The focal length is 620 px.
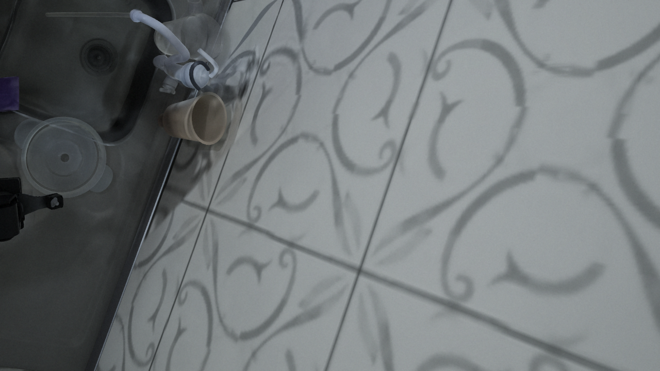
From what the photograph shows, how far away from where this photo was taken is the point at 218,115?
140.4 centimetres

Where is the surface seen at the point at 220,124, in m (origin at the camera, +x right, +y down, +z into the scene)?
(-0.248, -0.137, 1.403)

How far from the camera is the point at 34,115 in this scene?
149.7cm

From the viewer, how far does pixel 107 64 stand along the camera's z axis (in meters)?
1.637

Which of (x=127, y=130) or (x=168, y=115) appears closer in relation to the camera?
(x=168, y=115)

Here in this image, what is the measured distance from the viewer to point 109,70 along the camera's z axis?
1640 mm

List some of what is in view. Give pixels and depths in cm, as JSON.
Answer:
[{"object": "beige tapered container", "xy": [181, 121], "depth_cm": 133.7}, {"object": "white tap", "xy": [198, 76], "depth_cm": 129.2}, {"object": "drain strainer", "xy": [94, 55], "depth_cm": 162.7}, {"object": "translucent plastic lid", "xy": [83, 161], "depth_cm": 150.9}]

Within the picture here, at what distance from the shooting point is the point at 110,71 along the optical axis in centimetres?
164.2

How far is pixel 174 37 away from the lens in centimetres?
121.8

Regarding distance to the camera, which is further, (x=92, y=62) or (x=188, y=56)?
(x=92, y=62)

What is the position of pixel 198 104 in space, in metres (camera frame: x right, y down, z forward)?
(-0.299, -0.184, 1.404)

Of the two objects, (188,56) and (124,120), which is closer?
(188,56)

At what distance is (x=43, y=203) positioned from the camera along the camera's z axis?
121.5cm

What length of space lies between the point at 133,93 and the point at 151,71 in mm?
90

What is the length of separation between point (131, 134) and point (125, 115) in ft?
0.263

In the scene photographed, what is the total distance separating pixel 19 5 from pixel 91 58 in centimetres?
21.2

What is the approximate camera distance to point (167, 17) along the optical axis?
1628 mm

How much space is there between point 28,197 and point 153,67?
1.774 feet
